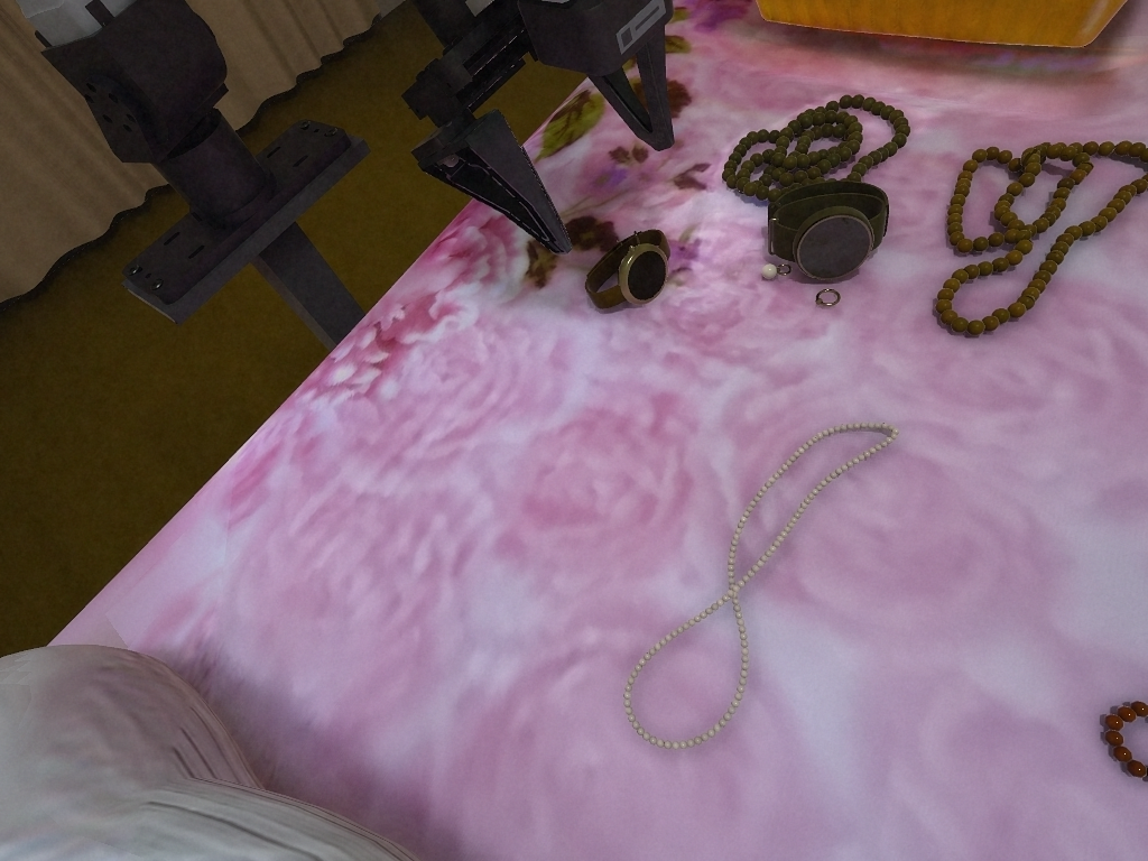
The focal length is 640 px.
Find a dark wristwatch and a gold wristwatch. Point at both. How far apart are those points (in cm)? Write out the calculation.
Dark wristwatch: at (809, 239), depth: about 33.5 cm
Gold wristwatch: at (638, 252), depth: about 35.8 cm
Gap across the image: about 8.8 cm
Depth gap = 35.8 - 33.5 = 2.3 cm
Distance = sqrt(gap across the image^2 + depth gap^2) = sqrt(8.8^2 + 2.3^2) = 9.1 cm
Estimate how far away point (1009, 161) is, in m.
0.360
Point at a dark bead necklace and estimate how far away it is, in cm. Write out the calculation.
Position in the image: (826, 158)
Edge pixels: (727, 185), (905, 117)
Span in the image = sqrt((905 - 727)^2 + (185 - 117)^2) = 191 px
Physical span: about 11.5 cm
Distance from the camera = focal length * physical span / span in the image = 640 * 11.5 / 191 = 38.5 cm
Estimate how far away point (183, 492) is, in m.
1.175
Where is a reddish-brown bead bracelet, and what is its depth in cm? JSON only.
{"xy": [1114, 722], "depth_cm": 21.6}
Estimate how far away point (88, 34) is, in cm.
36.6
